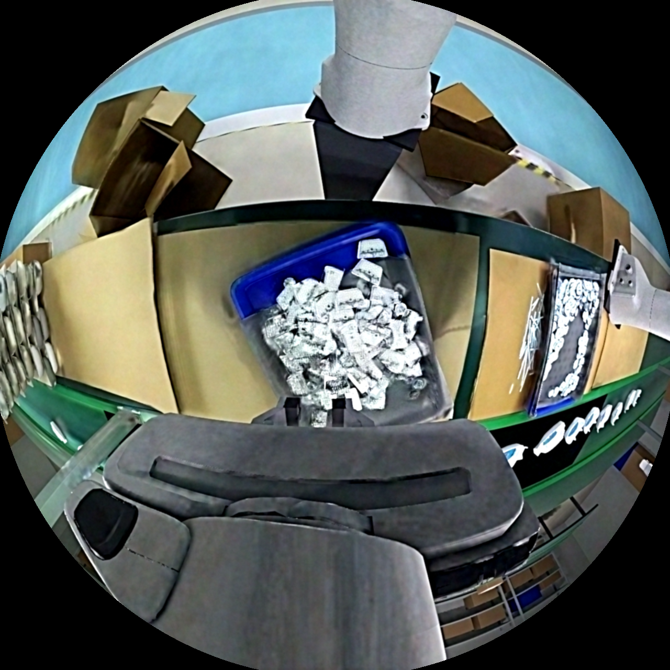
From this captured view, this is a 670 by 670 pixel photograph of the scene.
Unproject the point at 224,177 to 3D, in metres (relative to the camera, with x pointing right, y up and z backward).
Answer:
(-0.493, 0.700, -0.811)

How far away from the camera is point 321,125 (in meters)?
0.256

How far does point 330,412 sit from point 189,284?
0.312 metres

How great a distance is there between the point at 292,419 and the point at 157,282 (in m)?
0.354

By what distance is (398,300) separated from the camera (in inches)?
12.45

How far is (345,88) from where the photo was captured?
0.566ft

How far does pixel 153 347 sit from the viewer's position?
31.0 cm

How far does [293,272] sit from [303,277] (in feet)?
0.050

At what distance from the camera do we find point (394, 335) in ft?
1.018

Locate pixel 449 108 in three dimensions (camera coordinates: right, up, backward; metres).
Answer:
(0.425, 0.839, -0.510)

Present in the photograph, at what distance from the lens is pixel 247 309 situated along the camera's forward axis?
1.047ft

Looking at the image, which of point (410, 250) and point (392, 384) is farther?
point (392, 384)

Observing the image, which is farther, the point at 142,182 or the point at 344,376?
the point at 142,182

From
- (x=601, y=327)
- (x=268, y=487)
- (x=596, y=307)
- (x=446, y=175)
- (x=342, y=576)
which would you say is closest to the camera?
(x=342, y=576)

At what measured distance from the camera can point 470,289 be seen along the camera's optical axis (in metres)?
0.325

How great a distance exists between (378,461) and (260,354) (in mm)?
262

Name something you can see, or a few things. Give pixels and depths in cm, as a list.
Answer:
- cardboard sheet (512, 317): 33.7 cm

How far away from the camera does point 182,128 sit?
64.8 cm
